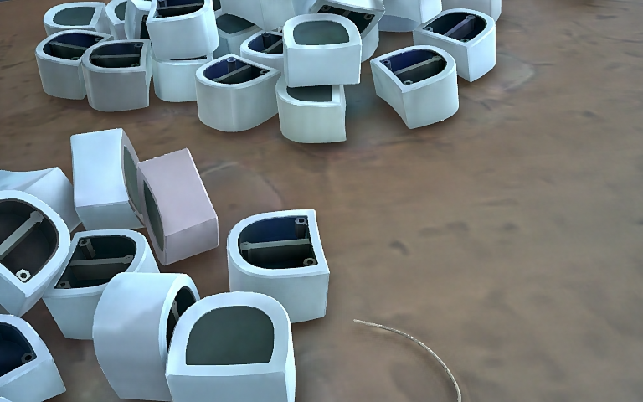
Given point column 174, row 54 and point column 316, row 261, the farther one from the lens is point column 174, row 54.
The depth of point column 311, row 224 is 0.361m.
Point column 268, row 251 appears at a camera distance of 0.352m.
